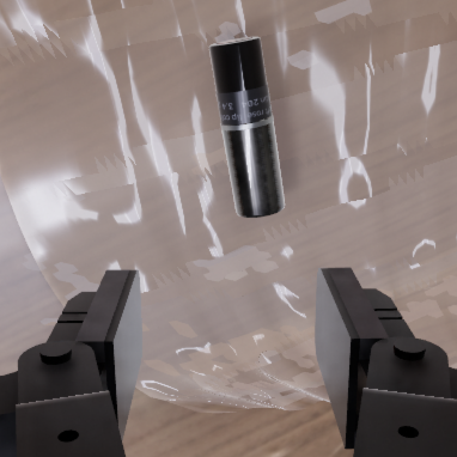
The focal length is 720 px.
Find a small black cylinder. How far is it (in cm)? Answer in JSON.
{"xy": [248, 113], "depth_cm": 24.4}
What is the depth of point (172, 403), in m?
0.302
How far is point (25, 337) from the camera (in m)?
0.291
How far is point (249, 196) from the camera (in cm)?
25.4
